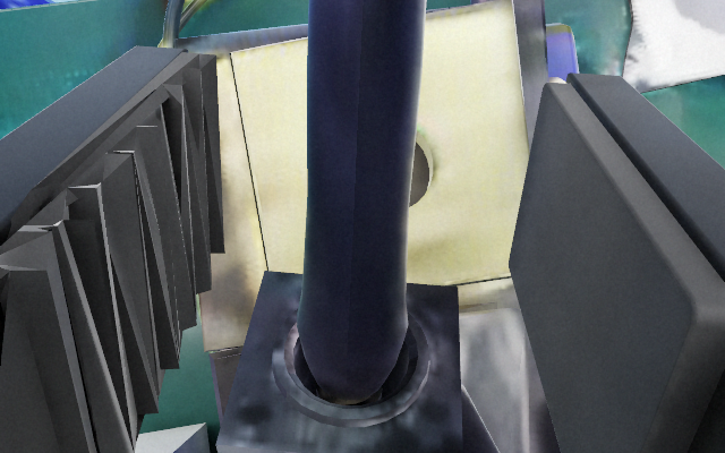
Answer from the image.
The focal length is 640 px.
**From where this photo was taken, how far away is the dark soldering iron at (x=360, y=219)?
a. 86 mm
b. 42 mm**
a.

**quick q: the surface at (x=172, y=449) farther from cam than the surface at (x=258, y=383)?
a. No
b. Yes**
b.

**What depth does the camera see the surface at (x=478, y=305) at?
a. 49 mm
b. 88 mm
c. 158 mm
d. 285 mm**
c.

